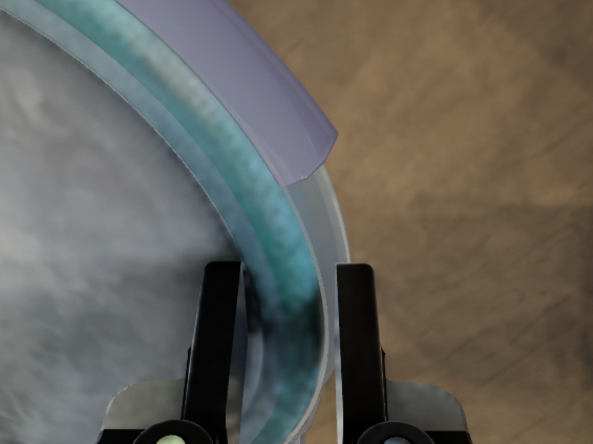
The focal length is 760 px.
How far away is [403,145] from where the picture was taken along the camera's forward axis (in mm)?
263

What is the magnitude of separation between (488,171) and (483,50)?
4.5 cm

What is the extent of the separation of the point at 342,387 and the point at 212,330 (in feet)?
0.08

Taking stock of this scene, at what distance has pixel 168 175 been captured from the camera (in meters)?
0.13

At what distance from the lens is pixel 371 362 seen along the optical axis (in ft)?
0.40

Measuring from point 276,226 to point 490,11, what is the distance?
0.433 feet

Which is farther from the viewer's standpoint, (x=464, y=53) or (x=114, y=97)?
(x=464, y=53)

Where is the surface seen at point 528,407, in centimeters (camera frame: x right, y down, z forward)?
(10.1, 8.1, 32.8)

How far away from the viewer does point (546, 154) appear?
250 mm

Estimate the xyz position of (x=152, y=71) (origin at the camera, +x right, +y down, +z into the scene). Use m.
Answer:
(-0.022, -0.023, 0.115)

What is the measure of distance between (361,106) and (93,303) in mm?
128

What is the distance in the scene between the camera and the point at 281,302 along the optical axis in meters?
0.14

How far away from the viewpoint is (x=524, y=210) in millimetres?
266

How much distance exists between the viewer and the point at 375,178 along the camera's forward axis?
274mm

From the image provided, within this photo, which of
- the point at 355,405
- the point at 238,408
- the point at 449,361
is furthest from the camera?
the point at 449,361

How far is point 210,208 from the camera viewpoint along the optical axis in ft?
0.45

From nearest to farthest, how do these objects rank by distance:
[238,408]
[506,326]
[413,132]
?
[238,408], [413,132], [506,326]

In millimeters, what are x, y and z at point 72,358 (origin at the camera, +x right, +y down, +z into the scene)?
(-53, 32, 178)

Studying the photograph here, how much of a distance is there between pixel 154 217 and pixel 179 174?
0.51 inches

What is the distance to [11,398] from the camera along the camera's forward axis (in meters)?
0.20

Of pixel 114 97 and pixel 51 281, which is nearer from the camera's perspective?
pixel 114 97

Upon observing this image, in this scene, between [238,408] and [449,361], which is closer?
[238,408]

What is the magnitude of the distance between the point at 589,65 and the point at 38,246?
16.7cm
